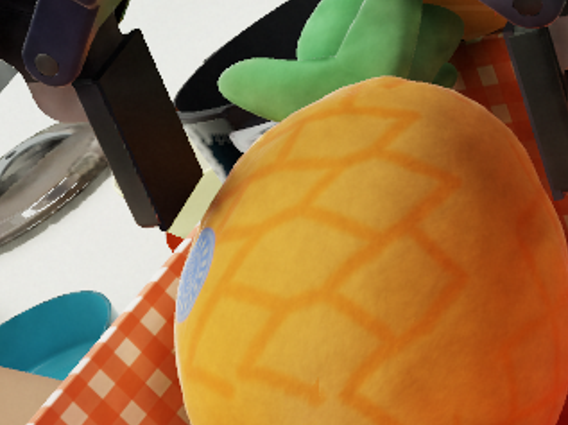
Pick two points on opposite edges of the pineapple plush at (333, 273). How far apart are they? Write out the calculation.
Actual size ≈ 8.2 cm
Edges: (177, 293), (566, 244)
Size in the image = √((566 − 177)² + (293 − 244)²) = 392 px
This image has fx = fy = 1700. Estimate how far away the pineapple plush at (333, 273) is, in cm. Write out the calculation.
Distance from the camera = focal length × actual size / size in the image = 1700 × 8.2 / 392 = 35.6 cm
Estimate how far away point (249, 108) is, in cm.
40.4
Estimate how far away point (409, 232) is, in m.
0.333
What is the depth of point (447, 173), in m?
0.342
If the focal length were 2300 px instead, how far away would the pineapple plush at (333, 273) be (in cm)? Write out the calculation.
Distance from the camera = focal length × actual size / size in the image = 2300 × 8.2 / 392 = 48.1 cm
